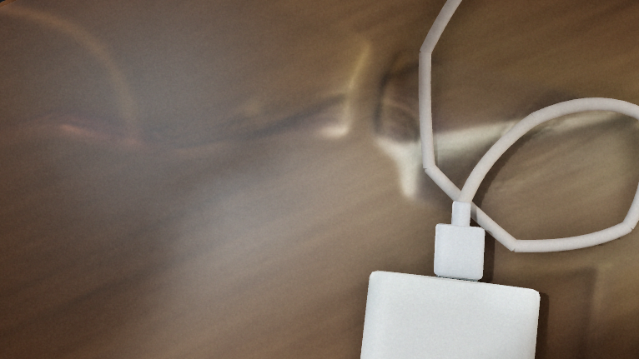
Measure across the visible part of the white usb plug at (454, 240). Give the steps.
True size ~ 1.4 cm
Endpoints: (435, 239), (484, 242)
Size in pixels = sqrt((484 - 435)**2 + (242 - 239)**2) = 49 px
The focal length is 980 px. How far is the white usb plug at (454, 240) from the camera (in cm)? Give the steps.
Distance = focal length * true size / size in pixels = 980 * 1.4 / 49 = 28.0 cm
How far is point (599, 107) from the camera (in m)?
0.30
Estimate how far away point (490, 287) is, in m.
0.28
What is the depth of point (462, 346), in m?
0.28
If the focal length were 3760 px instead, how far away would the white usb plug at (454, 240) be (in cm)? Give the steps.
Distance = focal length * true size / size in pixels = 3760 * 1.4 / 49 = 107.4 cm
